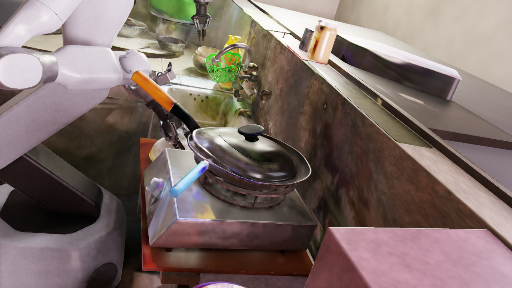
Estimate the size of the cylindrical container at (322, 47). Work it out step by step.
Actual size ≈ 10.8 cm
Opposite edges: (316, 61), (327, 26)
Apparent size = √((327 - 316)² + (61 - 26)²) = 37 px
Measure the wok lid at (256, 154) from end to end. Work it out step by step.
Actual size ≈ 24.0 cm
Opposite edges: (211, 127), (294, 177)
Apparent size = √((294 - 211)² + (177 - 127)²) = 97 px
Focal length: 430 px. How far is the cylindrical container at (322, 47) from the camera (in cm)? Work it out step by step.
Distance = focal length × actual size / apparent size = 430 × 10.8 / 37 = 125.5 cm
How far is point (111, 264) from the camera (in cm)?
149.7
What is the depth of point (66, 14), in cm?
98.4
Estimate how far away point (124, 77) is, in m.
1.15
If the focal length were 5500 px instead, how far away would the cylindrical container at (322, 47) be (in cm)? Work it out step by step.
Distance = focal length × actual size / apparent size = 5500 × 10.8 / 37 = 1605.4 cm
